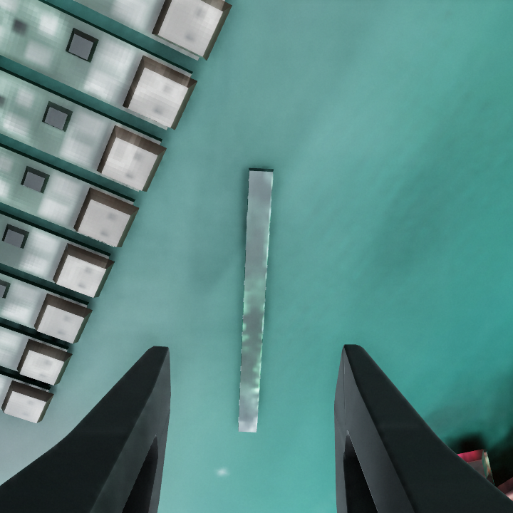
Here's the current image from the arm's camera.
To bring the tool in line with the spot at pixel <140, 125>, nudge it left.
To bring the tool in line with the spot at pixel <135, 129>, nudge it left.
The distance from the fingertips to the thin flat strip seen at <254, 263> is 19mm.
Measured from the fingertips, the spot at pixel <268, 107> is 45mm away.
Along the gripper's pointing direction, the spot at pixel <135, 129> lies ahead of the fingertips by 13mm.
